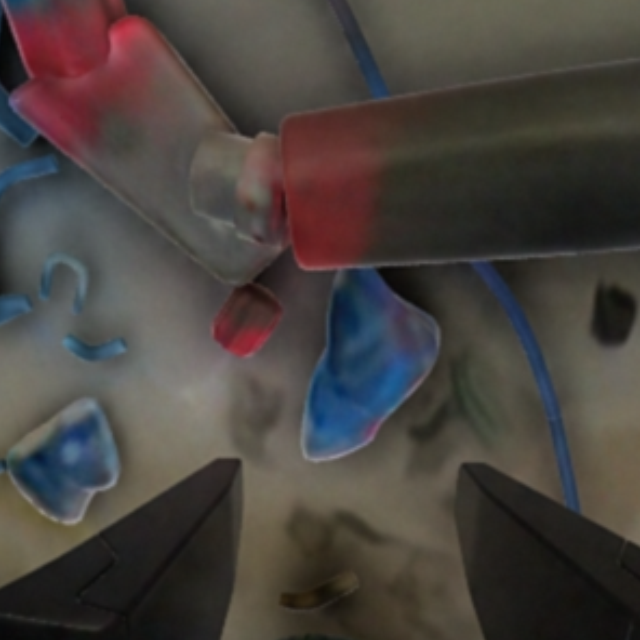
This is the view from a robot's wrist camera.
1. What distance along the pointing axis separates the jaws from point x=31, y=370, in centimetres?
3
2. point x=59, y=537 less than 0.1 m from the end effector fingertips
yes
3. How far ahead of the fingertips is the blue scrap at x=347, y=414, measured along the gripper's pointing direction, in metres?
0.02
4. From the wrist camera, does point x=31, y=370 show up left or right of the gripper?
left
